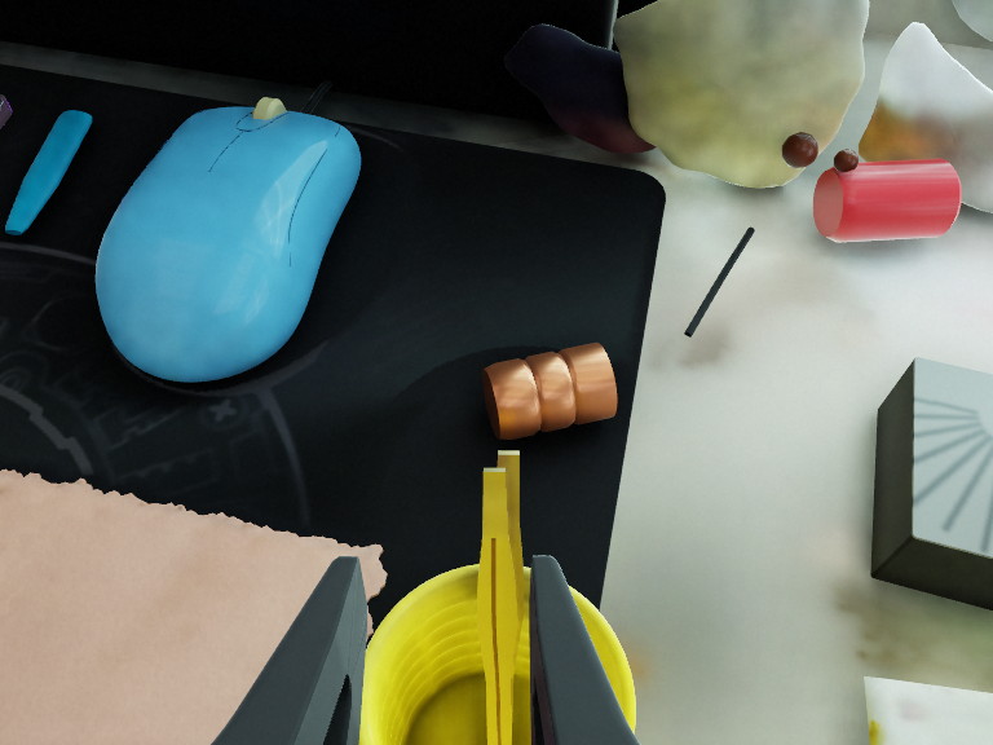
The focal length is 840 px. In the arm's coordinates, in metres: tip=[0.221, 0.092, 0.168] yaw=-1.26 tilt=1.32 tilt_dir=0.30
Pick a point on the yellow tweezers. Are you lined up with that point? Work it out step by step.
Yellow tweezers: pixel (507, 604)
Going straight down, the gripper lands at: (459, 729)
Error right in the picture ≈ 0.010 m
Error up in the picture ≈ 0.009 m
Picture right, in the arm's axes = (cos(yaw), sin(yaw)) = (cos(-1.26), sin(-1.26)) = (0.306, -0.952)
Picture up, in the arm's axes = (-sin(yaw), cos(yaw)) = (0.952, 0.306)
Move = error right * picture right + error up * picture up = 0.010 * (0.306, -0.952) + 0.009 * (0.952, 0.306) = (0.012, -0.007) m
Goal = tip + move = (0.221, 0.092) + (0.012, -0.007) = (0.233, 0.085) m
Distance to move = sqrt(0.012^2 + (-0.007)^2) = 0.014 m
Lined up (within 0.02 m)? 0.014 < 0.02, so yes
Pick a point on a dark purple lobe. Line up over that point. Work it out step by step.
Dark purple lobe: pixel (596, 73)
Going straight down, the gripper lands at: (459, 729)
Error right in the picture ≈ 0.042 m
Error up in the picture ≈ 0.197 m
Picture right, in the arm's axes = (cos(yaw), sin(yaw)) = (cos(-1.26), sin(-1.26)) = (0.306, -0.952)
Picture up, in the arm's axes = (-sin(yaw), cos(yaw)) = (0.952, 0.306)
Move = error right * picture right + error up * picture up = 0.042 * (0.306, -0.952) + 0.197 * (0.952, 0.306) = (0.200, 0.020) m
Goal = tip + move = (0.221, 0.092) + (0.200, 0.020) = (0.421, 0.112) m
Distance to move = sqrt(0.200^2 + 0.020^2) = 0.201 m
Lined up already (within 0.02 m)? 0.201 >= 0.02, so no
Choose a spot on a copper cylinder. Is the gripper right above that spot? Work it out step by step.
Copper cylinder: pixel (564, 400)
Going straight down, the gripper lands at: (459, 729)
Error right in the picture ≈ 0.028 m
Error up in the picture ≈ 0.080 m
Picture right, in the arm's axes = (cos(yaw), sin(yaw)) = (cos(-1.26), sin(-1.26)) = (0.306, -0.952)
Picture up, in the arm's axes = (-sin(yaw), cos(yaw)) = (0.952, 0.306)
Move = error right * picture right + error up * picture up = 0.028 * (0.306, -0.952) + 0.080 * (0.952, 0.306) = (0.085, -0.002) m
Goal = tip + move = (0.221, 0.092) + (0.085, -0.002) = (0.306, 0.090) m
Distance to move = sqrt(0.085^2 + (-0.002)^2) = 0.085 m
Lined up (within 0.02 m)? 0.085 >= 0.02, so no
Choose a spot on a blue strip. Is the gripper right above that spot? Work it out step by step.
Blue strip: pixel (66, 137)
Going straight down, the gripper lands at: (459, 729)
Error right in the picture ≈ -0.146 m
Error up in the picture ≈ 0.199 m
Picture right, in the arm's axes = (cos(yaw), sin(yaw)) = (cos(-1.26), sin(-1.26)) = (0.306, -0.952)
Picture up, in the arm's axes = (-sin(yaw), cos(yaw)) = (0.952, 0.306)
Move = error right * picture right + error up * picture up = -0.146 * (0.306, -0.952) + 0.199 * (0.952, 0.306) = (0.145, 0.200) m
Goal = tip + move = (0.221, 0.092) + (0.145, 0.200) = (0.366, 0.292) m
Distance to move = sqrt(0.145^2 + 0.200^2) = 0.247 m
Lined up (within 0.02 m)? 0.247 >= 0.02, so no
